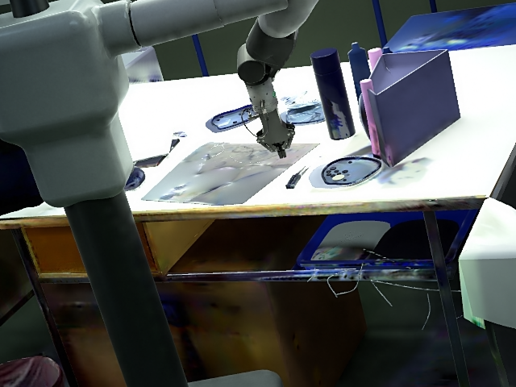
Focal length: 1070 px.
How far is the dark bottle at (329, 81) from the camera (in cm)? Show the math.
Actual size ~ 22.3 cm
Opposite edges: (322, 49), (343, 139)
Size in the image = sqrt((343 - 322)**2 + (139 - 49)**2) = 92 px
Distance = focal length * actual size / size in the image = 1070 * 22.3 / 92 = 259.4 cm
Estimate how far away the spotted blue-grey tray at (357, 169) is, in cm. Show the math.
Actual size ~ 16.7 cm
Opposite edges: (308, 178), (382, 165)
Size in the image = sqrt((382 - 308)**2 + (178 - 165)**2) = 75 px
Distance = focal length * actual size / size in the image = 1070 * 16.7 / 75 = 238.3 cm
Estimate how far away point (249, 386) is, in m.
2.555
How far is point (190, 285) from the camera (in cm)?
267.5
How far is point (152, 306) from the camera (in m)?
2.270
